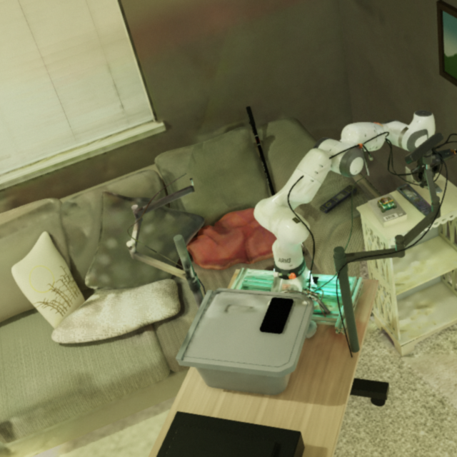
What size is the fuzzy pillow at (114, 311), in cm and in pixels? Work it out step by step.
Physical size ≈ 56.7 cm
Edges: (62, 321), (179, 301)
Apparent size = √((179 − 62)² + (321 − 301)²) = 119 px
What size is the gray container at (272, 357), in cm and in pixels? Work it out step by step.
Physical size ≈ 41.9 cm
Edges: (187, 331), (302, 346)
Apparent size = √((302 − 187)² + (346 − 331)²) = 116 px
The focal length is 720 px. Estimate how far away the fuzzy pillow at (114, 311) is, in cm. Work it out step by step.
Distance from the camera = focal length × physical size ÷ apparent size = 720 × 56.7 ÷ 119 = 343.1 cm
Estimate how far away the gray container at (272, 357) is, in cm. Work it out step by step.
Distance from the camera = focal length × physical size ÷ apparent size = 720 × 41.9 ÷ 116 = 260.1 cm
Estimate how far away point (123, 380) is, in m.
3.277
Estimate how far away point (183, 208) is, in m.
3.640
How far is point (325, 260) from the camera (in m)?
3.357
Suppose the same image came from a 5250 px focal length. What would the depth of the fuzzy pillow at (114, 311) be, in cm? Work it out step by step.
Distance from the camera = focal length × physical size ÷ apparent size = 5250 × 56.7 ÷ 119 = 2501.5 cm
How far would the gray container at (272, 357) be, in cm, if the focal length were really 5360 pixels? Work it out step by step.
Distance from the camera = focal length × physical size ÷ apparent size = 5360 × 41.9 ÷ 116 = 1936.1 cm
